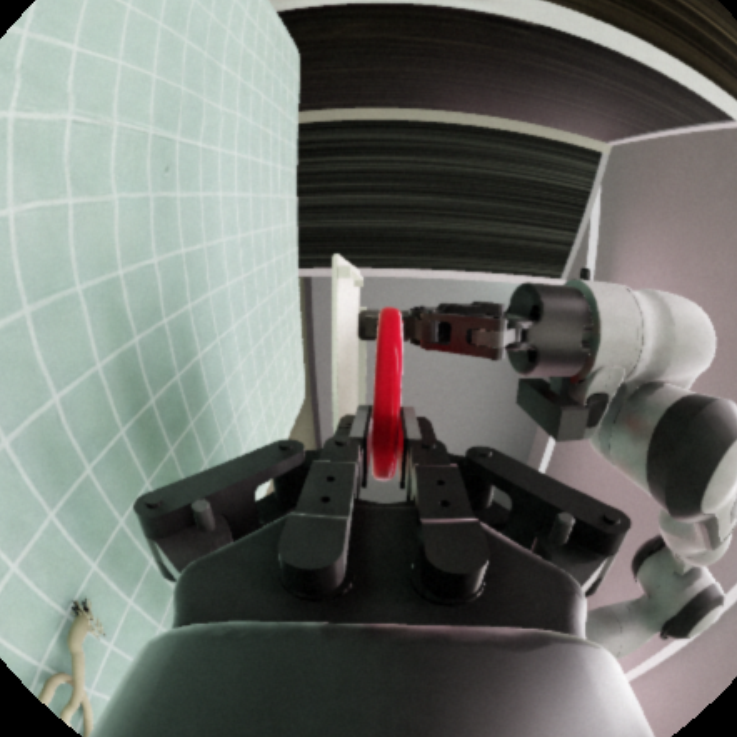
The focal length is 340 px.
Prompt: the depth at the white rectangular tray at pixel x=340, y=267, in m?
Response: 0.149 metres.

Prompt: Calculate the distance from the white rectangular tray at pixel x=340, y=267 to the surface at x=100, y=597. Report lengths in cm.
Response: 24.5 centimetres.

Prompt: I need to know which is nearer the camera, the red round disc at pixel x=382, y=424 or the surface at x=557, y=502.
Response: The surface at x=557, y=502.

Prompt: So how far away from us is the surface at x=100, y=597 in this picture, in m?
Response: 0.126 metres.

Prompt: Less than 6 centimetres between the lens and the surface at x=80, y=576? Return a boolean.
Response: False

